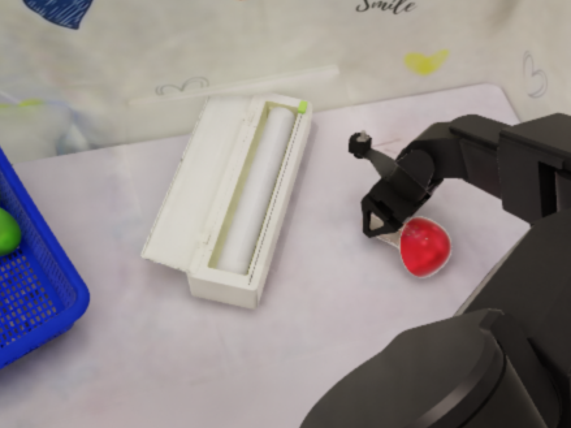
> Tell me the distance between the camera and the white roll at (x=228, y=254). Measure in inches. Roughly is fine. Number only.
37
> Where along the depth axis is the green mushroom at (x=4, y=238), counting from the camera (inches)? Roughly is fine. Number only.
38
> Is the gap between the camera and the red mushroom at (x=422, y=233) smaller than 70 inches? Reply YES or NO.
YES
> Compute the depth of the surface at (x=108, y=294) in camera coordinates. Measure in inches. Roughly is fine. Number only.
38
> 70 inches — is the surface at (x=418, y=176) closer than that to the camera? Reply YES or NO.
YES
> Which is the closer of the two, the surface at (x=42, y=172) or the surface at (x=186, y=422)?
surface at (x=186, y=422)
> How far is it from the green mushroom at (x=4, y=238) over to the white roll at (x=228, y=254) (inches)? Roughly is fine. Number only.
12
